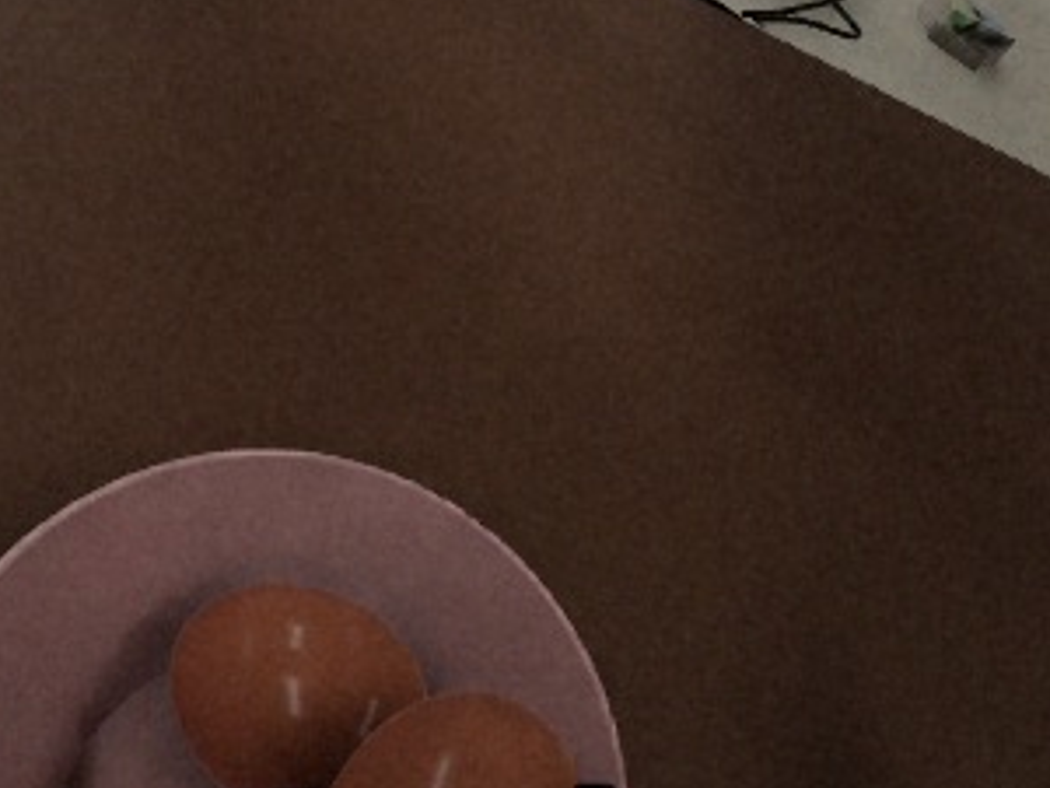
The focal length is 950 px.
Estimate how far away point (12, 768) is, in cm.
16.2
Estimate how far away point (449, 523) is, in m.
0.200
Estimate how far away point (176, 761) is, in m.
0.186
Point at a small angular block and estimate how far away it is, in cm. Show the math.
Pixel: (974, 47)
Opposite edges: (924, 2), (1004, 55)
Apparent size = √((1004 − 924)² + (55 − 2)²) = 96 px
Real size ≈ 7.5 cm
Distance from the camera = focal length × real size / apparent size = 950 × 7.5 / 96 = 74.2 cm
